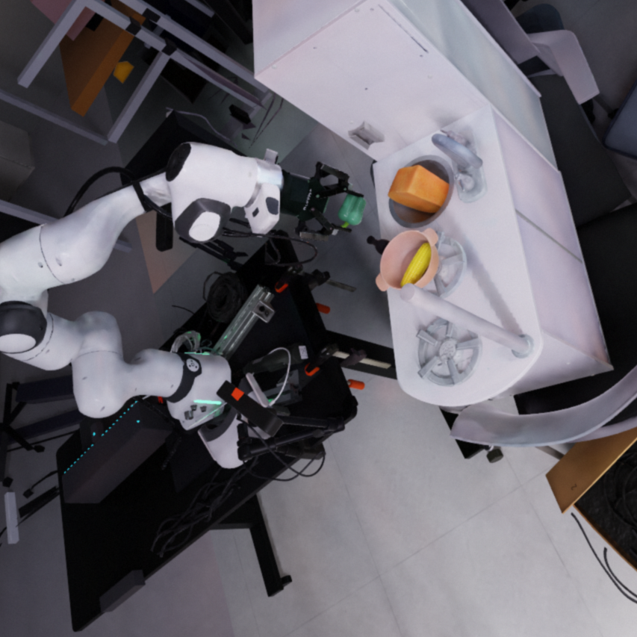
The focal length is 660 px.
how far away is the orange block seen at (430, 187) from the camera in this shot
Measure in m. 1.30
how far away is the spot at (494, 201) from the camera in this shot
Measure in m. 1.23
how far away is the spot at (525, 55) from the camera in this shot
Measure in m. 1.58
